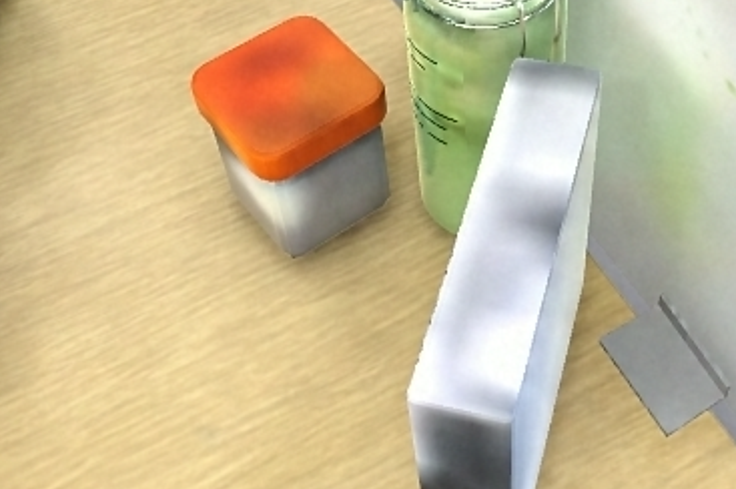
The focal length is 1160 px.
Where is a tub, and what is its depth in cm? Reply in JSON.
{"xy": [313, 87], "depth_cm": 52.4}
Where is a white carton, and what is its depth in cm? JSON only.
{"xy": [476, 351], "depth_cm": 36.9}
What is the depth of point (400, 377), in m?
0.53
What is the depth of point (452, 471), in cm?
39.5
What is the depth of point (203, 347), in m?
0.55
